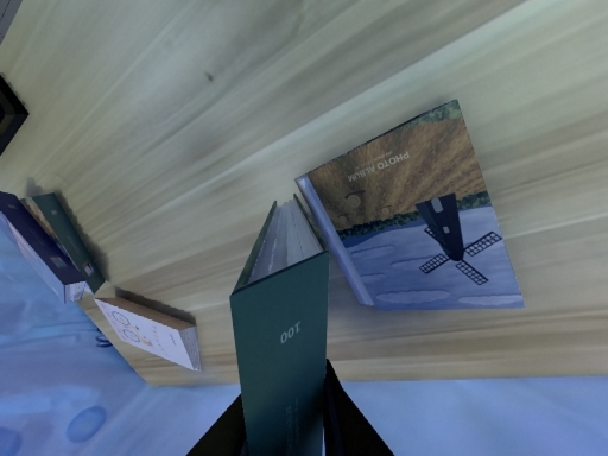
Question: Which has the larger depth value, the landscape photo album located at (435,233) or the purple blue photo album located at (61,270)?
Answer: the purple blue photo album

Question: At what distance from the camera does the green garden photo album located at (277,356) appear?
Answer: roughly 9.9 centimetres

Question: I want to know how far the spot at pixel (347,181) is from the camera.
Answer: roughly 22.2 centimetres

